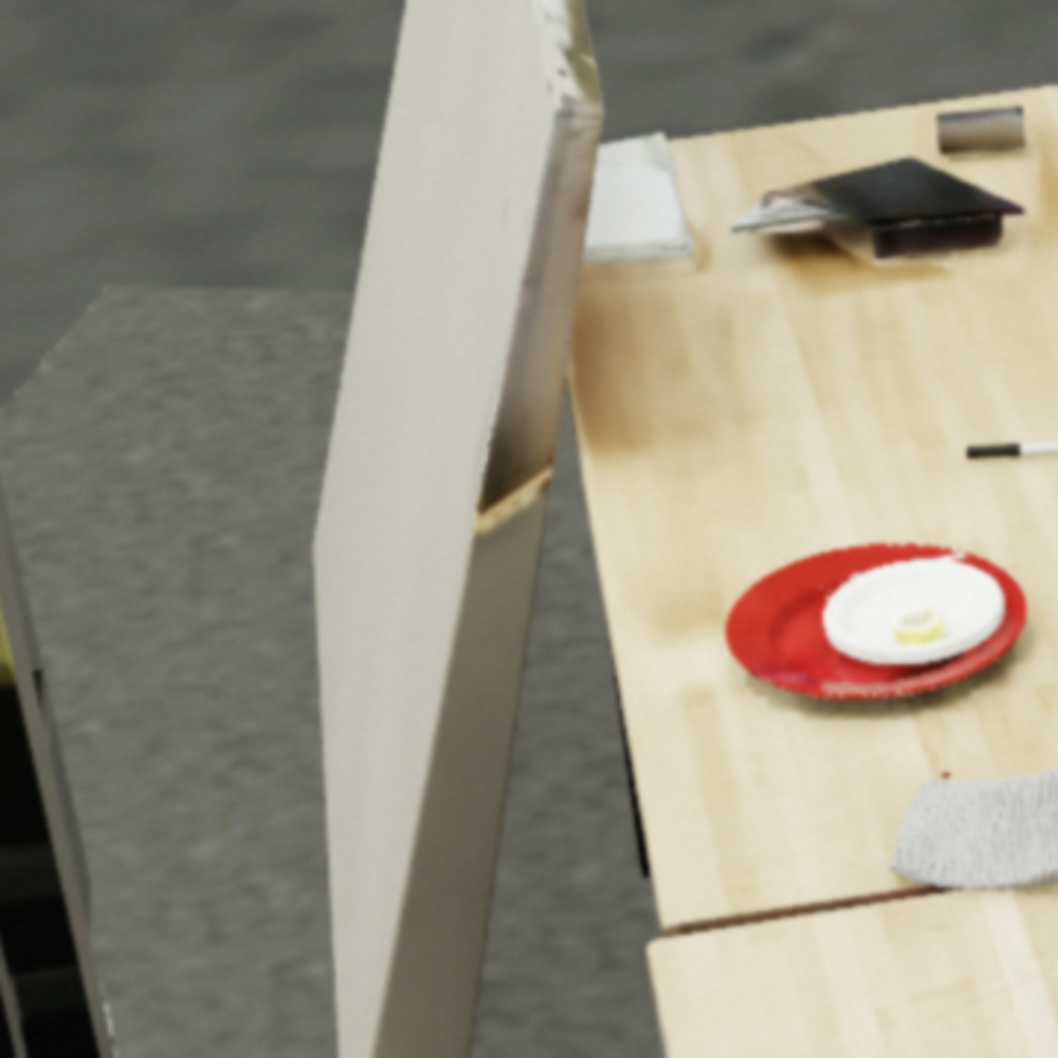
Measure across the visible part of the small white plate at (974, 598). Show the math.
True span: about 15.7 cm
Opposite edges: (822, 612), (1004, 612)
Span in the image = 1004 - 822 = 182 px
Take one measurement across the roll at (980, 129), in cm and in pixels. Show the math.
True span: about 9.0 cm
Opposite edges: (938, 134), (1023, 126)
Span in the image = sqrt((1023 - 938)^2 + (134 - 126)^2) = 85 px
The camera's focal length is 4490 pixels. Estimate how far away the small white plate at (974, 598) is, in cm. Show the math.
Depth = focal length * true span / span in the image = 4490 * 15.7 / 182 = 387.3 cm
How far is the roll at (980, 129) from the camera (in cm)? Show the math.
Depth = focal length * true span / span in the image = 4490 * 9.0 / 85 = 475.4 cm
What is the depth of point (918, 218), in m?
4.524
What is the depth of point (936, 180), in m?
4.593
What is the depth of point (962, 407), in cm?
422.9
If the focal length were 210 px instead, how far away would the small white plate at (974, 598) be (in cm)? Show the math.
Depth = focal length * true span / span in the image = 210 * 15.7 / 182 = 18.1 cm
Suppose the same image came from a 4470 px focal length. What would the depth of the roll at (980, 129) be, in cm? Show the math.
Depth = focal length * true span / span in the image = 4470 * 9.0 / 85 = 473.3 cm
